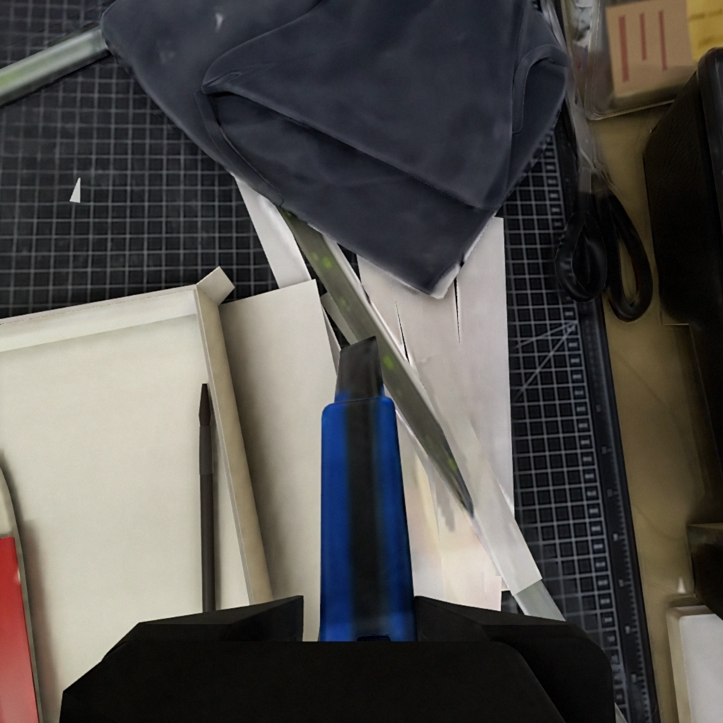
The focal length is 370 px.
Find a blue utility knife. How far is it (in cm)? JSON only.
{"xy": [378, 583], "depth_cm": 12.2}
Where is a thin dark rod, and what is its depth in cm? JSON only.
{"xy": [209, 599], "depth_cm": 18.6}
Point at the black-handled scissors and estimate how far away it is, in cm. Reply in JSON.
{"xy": [579, 140], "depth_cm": 24.7}
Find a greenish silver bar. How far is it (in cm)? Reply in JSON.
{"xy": [62, 66], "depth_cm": 22.3}
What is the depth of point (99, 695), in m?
0.053
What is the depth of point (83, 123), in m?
0.221
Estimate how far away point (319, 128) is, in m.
0.206
